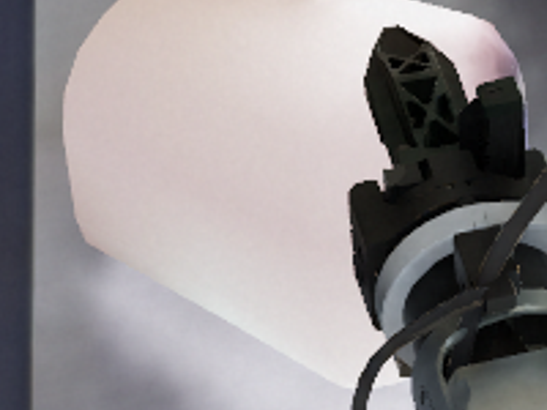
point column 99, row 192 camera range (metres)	1.61
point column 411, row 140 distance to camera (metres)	1.51
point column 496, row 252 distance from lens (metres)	1.44
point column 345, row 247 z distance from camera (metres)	1.54
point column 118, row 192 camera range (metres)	1.60
